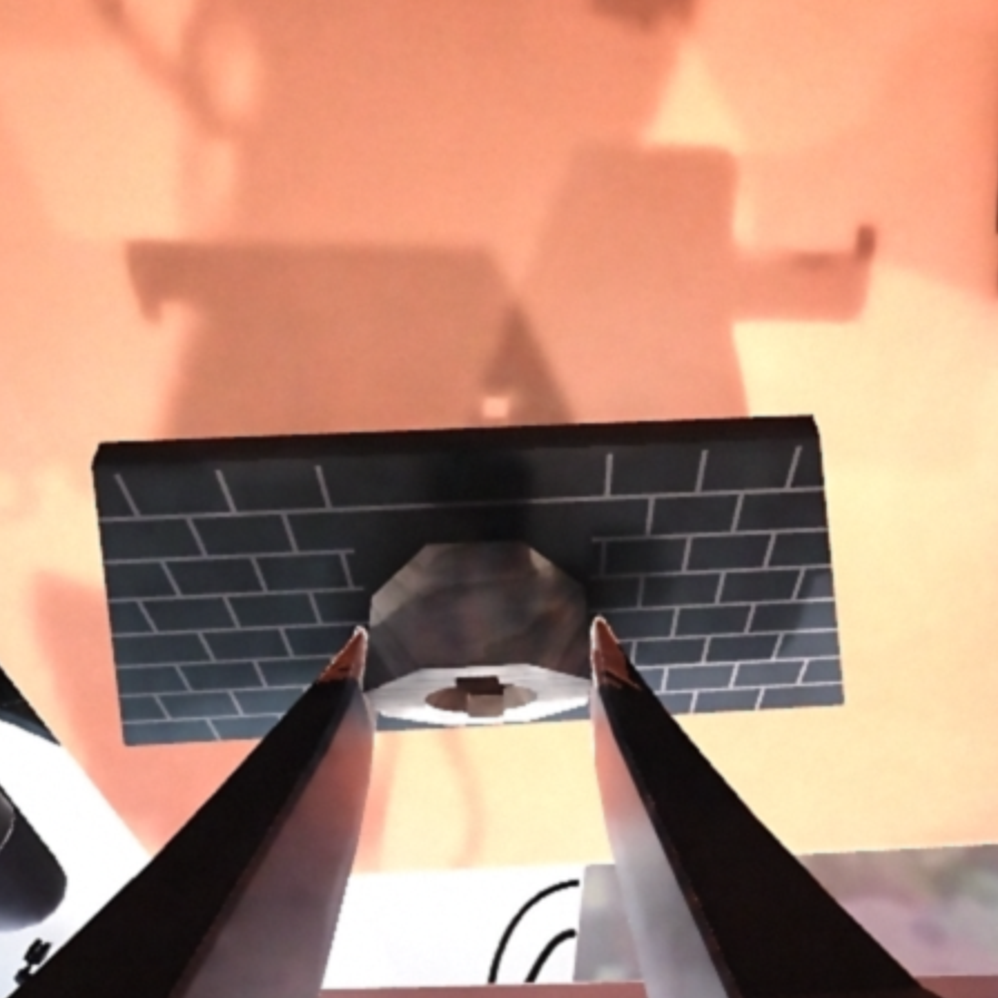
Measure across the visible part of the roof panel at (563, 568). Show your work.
Real span ≈ 12.0 cm
Edges: (107, 594), (830, 553)
Span in the image = √((830 - 107)² + (594 - 553)²) = 724 px
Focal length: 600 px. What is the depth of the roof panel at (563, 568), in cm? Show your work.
Distance = focal length · real span / span in the image = 600 · 12.0 / 724 = 9.9 cm
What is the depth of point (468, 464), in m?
0.087
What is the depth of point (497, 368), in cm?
16.4
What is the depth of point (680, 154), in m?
0.139
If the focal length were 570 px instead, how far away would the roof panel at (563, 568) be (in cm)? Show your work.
Distance = focal length · real span / span in the image = 570 · 12.0 / 724 = 9.4 cm
